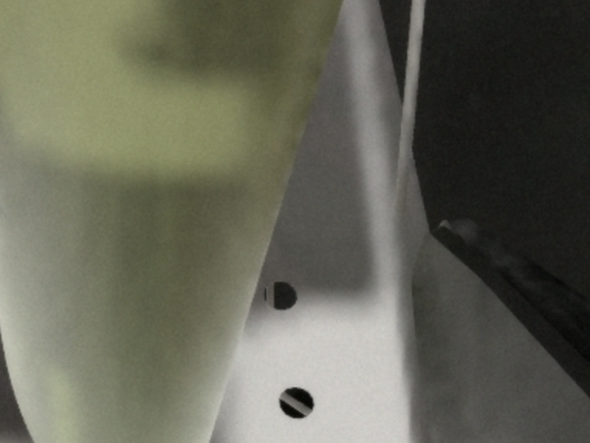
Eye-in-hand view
farther of the green bottle @ (147, 106) and point (16, 168) = point (16, 168)
point (6, 155) range from camera (centimetres) = 16.1
farther item, point (102, 304) vs point (211, 41) = point (102, 304)
sensor-to-point (496, 426) distance (centimetres) = 12.1
point (72, 212) distance to camera (centimetres) = 15.3
viewer distance to point (468, 432) (centimetres) = 13.1
